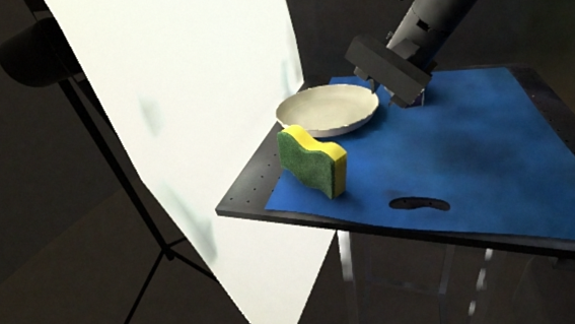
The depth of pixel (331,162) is 35cm.
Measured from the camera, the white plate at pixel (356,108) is 59cm away.
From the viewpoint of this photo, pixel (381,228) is 35cm away.
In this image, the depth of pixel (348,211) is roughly 37cm.
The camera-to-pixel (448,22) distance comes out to 32cm.
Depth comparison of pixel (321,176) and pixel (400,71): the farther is pixel (321,176).
